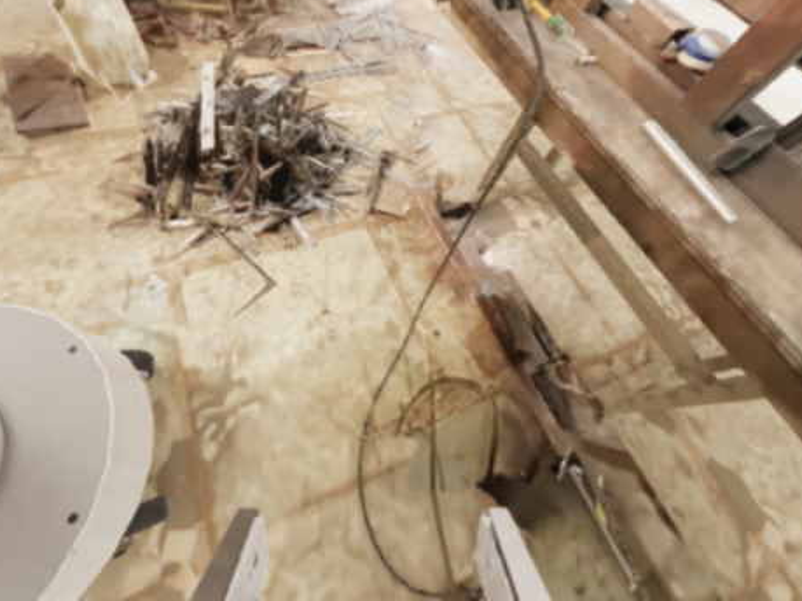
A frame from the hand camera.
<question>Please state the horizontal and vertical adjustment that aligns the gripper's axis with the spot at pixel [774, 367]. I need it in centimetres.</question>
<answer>right 37.1 centimetres, down 8.2 centimetres</answer>
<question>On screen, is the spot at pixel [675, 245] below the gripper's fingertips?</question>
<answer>no</answer>
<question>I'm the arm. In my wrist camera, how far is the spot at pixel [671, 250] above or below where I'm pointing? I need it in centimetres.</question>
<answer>up 1.6 centimetres</answer>
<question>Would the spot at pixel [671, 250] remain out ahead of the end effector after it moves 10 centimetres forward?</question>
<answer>yes</answer>
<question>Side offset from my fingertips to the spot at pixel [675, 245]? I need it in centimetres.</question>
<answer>right 32.0 centimetres</answer>
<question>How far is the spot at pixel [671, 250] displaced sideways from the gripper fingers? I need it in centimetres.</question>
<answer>right 32.1 centimetres</answer>
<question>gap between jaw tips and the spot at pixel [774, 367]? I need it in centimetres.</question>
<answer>44.1 centimetres</answer>
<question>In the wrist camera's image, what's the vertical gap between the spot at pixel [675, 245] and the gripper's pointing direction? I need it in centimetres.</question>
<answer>up 2.2 centimetres</answer>
